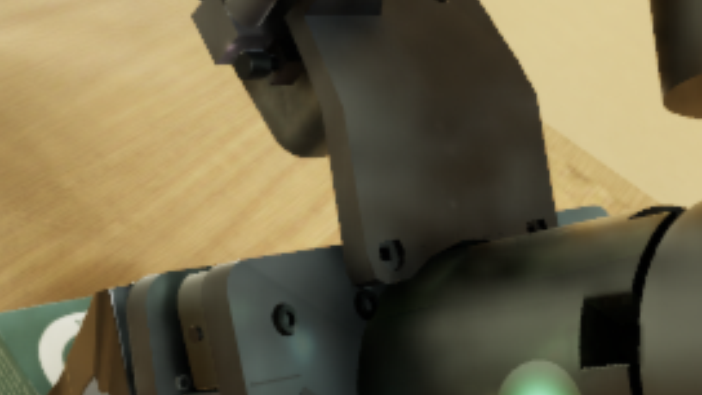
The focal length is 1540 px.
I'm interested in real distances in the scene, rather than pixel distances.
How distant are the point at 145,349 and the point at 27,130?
0.644 ft

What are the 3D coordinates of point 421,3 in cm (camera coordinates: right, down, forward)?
(1.3, -3.7, 29.8)

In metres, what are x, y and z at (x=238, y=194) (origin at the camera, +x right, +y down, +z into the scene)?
(-0.034, -0.001, 0.463)

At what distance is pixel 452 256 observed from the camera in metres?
0.268

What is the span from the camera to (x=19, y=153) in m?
0.431

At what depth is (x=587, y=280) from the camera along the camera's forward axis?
0.770 ft

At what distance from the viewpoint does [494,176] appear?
11.29 inches

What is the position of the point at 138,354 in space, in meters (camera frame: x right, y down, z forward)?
(-0.036, 0.027, 0.261)

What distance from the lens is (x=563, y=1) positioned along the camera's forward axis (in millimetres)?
573

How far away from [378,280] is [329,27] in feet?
0.155

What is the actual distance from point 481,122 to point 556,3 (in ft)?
0.972

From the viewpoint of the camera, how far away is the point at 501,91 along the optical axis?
29.4cm

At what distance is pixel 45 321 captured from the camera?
34.3cm

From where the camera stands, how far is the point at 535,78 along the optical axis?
0.585m

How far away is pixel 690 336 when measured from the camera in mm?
215
